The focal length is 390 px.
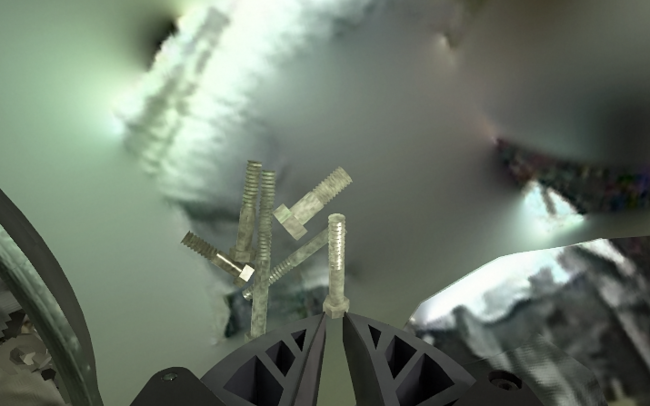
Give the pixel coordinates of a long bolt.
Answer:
(262, 232)

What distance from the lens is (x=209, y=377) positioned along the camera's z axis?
86mm

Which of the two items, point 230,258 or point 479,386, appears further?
point 230,258

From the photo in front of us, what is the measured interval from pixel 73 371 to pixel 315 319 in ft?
0.215

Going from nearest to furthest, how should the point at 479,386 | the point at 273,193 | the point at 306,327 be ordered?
1. the point at 479,386
2. the point at 306,327
3. the point at 273,193

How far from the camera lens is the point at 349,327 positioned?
12.1cm

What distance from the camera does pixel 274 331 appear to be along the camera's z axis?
11.3 cm

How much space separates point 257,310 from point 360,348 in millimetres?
57

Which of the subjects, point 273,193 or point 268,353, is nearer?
point 268,353

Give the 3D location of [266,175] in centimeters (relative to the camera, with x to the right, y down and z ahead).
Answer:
(-2.1, -1.0, 14.0)

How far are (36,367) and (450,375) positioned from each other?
0.390 feet

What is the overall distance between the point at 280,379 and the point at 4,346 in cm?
8.9

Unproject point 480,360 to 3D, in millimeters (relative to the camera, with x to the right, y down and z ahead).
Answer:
(59, 60, 147)

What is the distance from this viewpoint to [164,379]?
7.2 cm

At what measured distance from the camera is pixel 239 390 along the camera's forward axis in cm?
9.0

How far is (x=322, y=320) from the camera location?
0.402ft

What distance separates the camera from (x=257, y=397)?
0.317ft

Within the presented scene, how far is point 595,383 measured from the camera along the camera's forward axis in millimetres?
119
